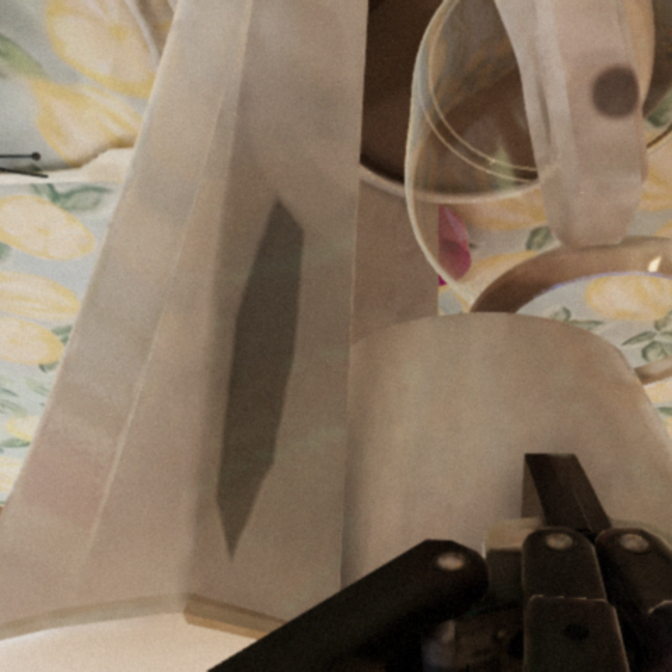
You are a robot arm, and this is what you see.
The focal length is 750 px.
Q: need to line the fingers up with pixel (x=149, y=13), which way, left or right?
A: Left
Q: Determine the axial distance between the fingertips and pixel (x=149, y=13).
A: 9.7 inches
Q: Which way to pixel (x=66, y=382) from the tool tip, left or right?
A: Left
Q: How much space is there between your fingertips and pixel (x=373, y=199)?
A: 10.2 inches
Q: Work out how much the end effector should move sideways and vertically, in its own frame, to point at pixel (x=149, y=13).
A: Left: 6.4 inches, then up: 5.5 inches
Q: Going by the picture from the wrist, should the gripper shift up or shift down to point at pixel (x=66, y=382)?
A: Up
